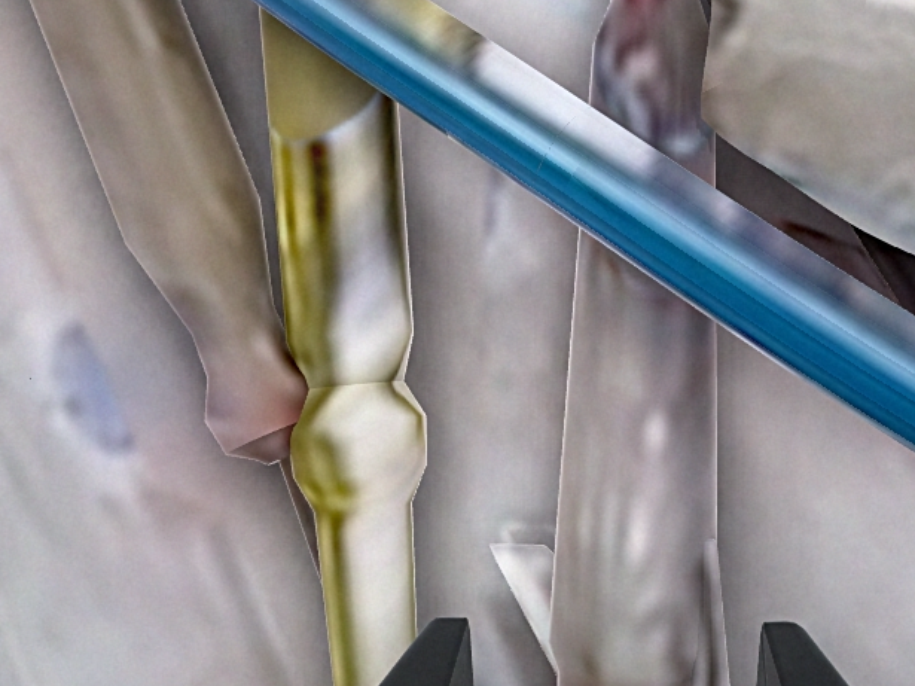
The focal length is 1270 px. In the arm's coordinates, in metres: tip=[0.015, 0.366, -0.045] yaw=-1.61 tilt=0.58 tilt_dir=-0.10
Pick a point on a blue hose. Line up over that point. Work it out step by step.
Blue hose: pixel (418, 39)
Spot straight below the gripper: (609, 643)
Offset right in the image ≈ -0.018 m
Offset up in the image ≈ 0.057 m
Image right, in the arm's axes = (cos(yaw), sin(yaw)) = (cos(-1.61), sin(-1.61)) = (-0.039, -0.999)
Image up, in the arm's axes = (-sin(yaw), cos(yaw)) = (0.999, -0.039)
Move = offset right × image right + offset up × image up = -0.018 × (-0.039, -0.999) + 0.057 × (0.999, -0.039) = (0.058, 0.016) m
Goal = tip + move = (0.015, 0.366) + (0.058, 0.016) = (0.073, 0.382) m
Distance to move = √(0.058² + 0.016²) = 0.060 m
Lined up before moving (within 0.02 m)? 0.060 ≥ 0.02, so no
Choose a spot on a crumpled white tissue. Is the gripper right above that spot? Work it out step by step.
Crumpled white tissue: pixel (872, 52)
Spot straight below the gripper: (609, 643)
Offset right in the image ≈ 0.026 m
Offset up in the image ≈ 0.057 m
Image right, in the arm's axes = (cos(yaw), sin(yaw)) = (cos(-1.61), sin(-1.61)) = (-0.039, -0.999)
Image up, in the arm's axes = (-sin(yaw), cos(yaw)) = (0.999, -0.039)
Move = offset right × image right + offset up × image up = 0.026 × (-0.039, -0.999) + 0.057 × (0.999, -0.039) = (0.056, -0.028) m
Goal = tip + move = (0.015, 0.366) + (0.056, -0.028) = (0.071, 0.338) m
Distance to move = √(0.056² + (-0.028)²) = 0.063 m
Lined up (within 0.02 m)? 0.063 ≥ 0.02, so no
